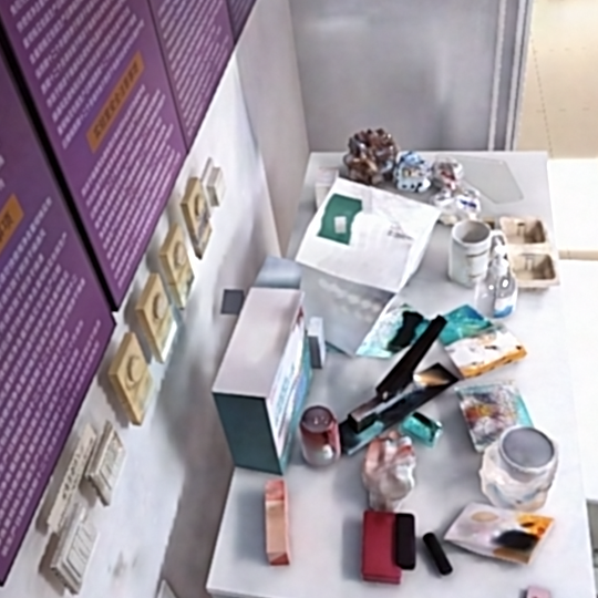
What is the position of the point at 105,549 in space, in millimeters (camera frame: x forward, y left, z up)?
(1096, 295, -383)

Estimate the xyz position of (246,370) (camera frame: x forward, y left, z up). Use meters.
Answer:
(1.204, 0.088, -0.118)

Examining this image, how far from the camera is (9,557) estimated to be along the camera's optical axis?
31.26 inches

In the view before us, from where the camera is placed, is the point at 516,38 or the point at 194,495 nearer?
the point at 194,495

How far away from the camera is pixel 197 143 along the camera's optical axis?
1.522 metres

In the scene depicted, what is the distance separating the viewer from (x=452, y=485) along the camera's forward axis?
1.305 m

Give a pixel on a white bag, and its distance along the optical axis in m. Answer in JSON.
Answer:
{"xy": [360, 236], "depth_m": 1.485}

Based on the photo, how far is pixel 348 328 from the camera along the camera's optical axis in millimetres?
1474

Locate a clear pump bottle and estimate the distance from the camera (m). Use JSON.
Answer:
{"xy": [493, 306], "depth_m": 1.517}

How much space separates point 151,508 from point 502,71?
1.999 m

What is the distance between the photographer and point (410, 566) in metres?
1.172

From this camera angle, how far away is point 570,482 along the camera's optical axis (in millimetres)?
1294

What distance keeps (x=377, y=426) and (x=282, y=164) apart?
1.264 m

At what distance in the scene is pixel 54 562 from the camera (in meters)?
0.886

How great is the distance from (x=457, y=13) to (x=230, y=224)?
1.220 meters

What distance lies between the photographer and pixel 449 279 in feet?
5.385

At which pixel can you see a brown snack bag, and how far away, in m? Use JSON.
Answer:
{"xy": [373, 158], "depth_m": 1.861}

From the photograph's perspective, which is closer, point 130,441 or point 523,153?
point 130,441

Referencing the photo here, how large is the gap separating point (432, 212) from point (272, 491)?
672 mm

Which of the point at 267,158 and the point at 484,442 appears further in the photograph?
the point at 267,158
